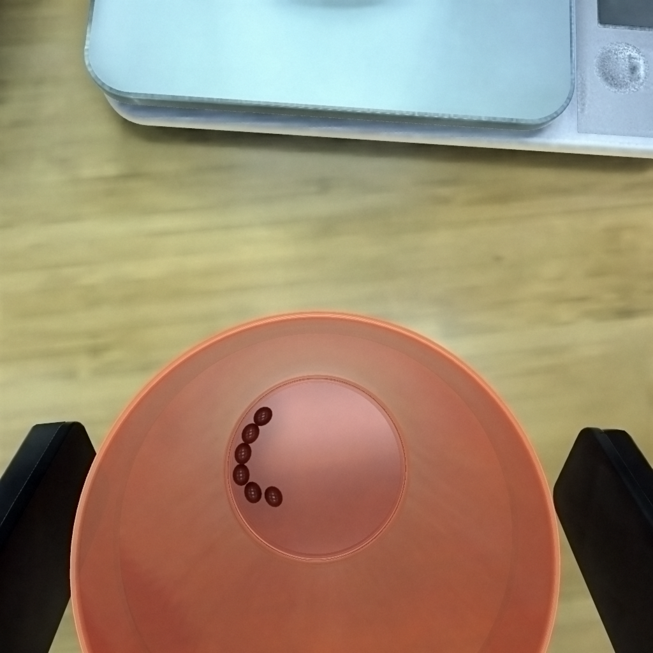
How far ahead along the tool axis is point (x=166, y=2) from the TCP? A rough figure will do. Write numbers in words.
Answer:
eleven centimetres
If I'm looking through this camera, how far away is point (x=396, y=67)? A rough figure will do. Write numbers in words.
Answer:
fourteen centimetres
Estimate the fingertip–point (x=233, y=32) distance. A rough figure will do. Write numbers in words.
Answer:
twelve centimetres
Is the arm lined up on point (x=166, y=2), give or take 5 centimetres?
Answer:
no
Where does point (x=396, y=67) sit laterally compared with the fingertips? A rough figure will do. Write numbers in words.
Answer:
right by two centimetres
